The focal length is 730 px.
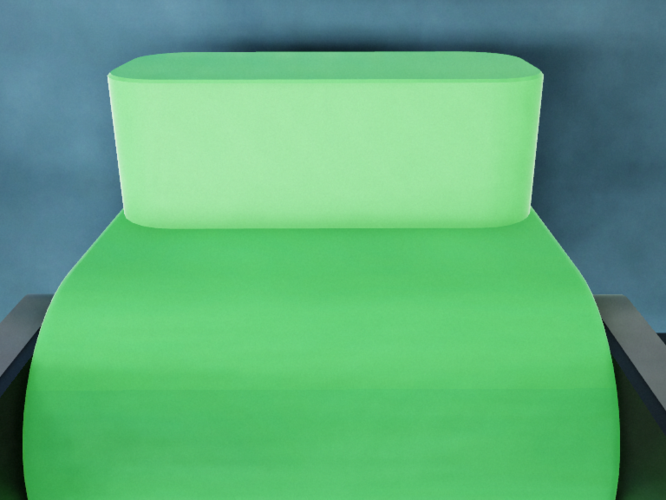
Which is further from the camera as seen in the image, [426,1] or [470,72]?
[426,1]

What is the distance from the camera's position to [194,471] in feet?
0.248

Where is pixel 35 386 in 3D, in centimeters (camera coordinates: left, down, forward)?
(3.1, 1.4, 7.7)

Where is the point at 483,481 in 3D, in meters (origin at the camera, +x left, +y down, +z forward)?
(-0.016, 0.024, 0.075)

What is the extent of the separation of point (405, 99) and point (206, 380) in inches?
1.72

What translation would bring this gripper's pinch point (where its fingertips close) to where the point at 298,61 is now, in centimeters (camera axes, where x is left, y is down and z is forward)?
(0.4, -4.3, 1.1)

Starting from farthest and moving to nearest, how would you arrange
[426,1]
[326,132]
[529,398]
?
1. [426,1]
2. [326,132]
3. [529,398]

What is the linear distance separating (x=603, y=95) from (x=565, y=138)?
1.0 centimetres

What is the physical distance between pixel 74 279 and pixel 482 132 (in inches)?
2.14

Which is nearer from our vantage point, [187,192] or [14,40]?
[187,192]

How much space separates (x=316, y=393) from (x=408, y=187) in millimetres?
35

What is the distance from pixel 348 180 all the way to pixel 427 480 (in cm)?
4.1

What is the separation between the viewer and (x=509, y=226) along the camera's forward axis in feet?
0.332

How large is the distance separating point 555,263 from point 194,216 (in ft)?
0.158

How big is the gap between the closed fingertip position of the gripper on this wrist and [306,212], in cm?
2.0

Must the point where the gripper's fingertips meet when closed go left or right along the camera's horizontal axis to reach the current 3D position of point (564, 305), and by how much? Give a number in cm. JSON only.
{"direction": "right", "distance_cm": 2.7}

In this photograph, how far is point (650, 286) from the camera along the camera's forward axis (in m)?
0.149

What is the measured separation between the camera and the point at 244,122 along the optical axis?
95 mm

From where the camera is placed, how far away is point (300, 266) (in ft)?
0.292

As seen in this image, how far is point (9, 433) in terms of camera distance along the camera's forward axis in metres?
0.073

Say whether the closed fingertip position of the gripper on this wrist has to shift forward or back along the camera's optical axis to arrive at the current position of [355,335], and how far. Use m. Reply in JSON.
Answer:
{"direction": "back", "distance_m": 0.019}

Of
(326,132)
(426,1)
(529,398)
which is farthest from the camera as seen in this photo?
(426,1)

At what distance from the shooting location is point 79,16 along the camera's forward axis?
0.428 ft

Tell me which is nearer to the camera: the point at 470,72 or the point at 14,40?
the point at 470,72

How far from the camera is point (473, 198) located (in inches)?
3.90

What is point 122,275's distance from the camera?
8.7 centimetres

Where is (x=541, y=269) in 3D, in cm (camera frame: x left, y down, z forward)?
(-2.5, 0.2, 8.7)
